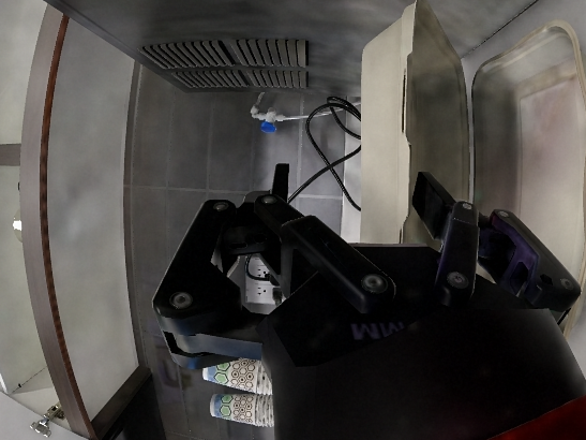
1. In the actual world, the point at (455, 166) is how far from the point at (517, 108)? Report lengths in cm. Number only.
8.3
2. What's the distance to the point at (14, 340) from the camera position? Report lengths in cm. Number only.
52.5
3. Looking at this photo, is the point at (339, 155) farther from the camera than the point at (163, 56)? Yes or no?
yes
4. Which is closest to the camera between the point at (218, 240) and the point at (517, 108)?
point at (218, 240)
5. What's the distance from my viewpoint to the point at (455, 166)? Report lengths in cm. Number only.
25.9
6. Distance from the point at (339, 155) to the point at (203, 60)? Report lengths in cm. Number only.
37.9
7. Is the point at (203, 60) more distant from the camera than 25 cm? Yes or no?
yes
